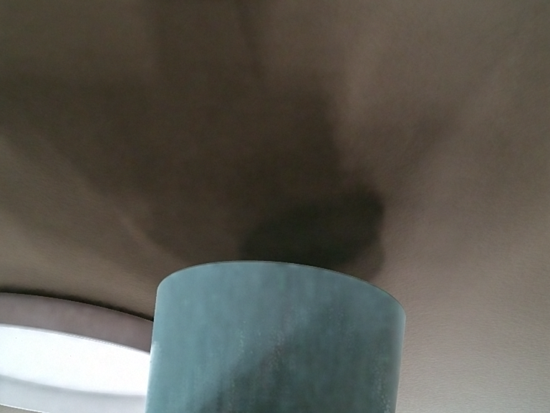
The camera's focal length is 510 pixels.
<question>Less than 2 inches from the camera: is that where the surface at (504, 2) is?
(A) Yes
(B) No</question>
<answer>(B)</answer>
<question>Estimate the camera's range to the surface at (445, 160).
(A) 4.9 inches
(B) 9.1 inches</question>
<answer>(A)</answer>
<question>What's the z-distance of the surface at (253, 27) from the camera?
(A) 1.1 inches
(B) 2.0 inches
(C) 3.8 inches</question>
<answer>(C)</answer>
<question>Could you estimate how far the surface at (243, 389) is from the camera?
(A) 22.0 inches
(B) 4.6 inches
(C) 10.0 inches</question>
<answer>(B)</answer>
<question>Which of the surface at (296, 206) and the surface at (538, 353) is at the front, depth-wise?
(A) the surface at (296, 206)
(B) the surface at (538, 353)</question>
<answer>(A)</answer>
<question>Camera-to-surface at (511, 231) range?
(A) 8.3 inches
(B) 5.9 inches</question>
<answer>(B)</answer>
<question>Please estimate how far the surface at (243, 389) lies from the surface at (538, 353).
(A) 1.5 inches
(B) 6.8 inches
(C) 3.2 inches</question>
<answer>(B)</answer>
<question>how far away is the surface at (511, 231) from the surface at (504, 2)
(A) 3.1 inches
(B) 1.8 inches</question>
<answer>(A)</answer>
